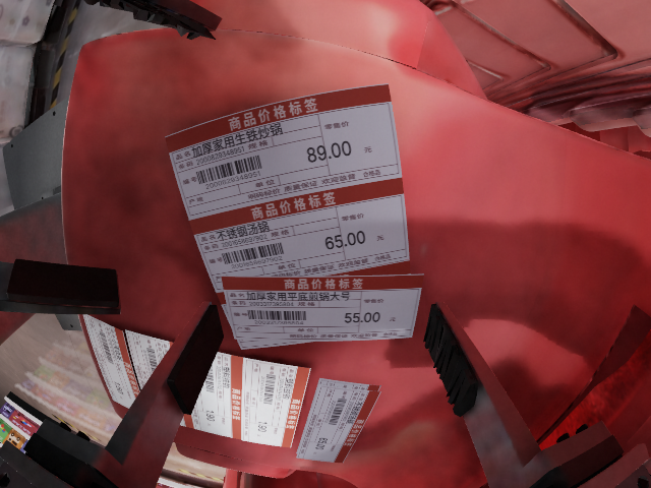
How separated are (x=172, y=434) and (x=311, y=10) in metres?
0.163

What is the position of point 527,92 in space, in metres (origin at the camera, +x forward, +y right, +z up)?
(0.199, 0.194, 0.146)

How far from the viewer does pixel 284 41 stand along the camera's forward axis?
92 millimetres

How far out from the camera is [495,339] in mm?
141

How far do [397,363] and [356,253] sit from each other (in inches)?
3.08

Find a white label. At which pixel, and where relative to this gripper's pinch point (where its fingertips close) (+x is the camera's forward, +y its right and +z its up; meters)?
(295, 310), offset (0.010, -0.013, 0.004)

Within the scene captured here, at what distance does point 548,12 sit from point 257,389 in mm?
293

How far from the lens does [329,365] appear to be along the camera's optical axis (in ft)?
0.508

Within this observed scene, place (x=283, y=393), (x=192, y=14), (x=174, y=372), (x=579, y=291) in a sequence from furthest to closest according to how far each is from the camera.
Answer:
1. (x=283, y=393)
2. (x=579, y=291)
3. (x=174, y=372)
4. (x=192, y=14)

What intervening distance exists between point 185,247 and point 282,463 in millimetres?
198

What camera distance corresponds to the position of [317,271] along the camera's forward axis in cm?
12.7

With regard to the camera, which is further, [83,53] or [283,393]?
[283,393]

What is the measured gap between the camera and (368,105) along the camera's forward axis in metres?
0.100

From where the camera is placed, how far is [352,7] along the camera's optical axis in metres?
0.086

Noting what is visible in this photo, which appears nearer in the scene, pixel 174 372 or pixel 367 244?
pixel 174 372

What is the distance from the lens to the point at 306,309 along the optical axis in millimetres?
132

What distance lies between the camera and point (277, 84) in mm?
99

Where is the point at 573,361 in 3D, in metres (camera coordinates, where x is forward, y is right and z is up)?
(0.103, 0.132, -0.063)
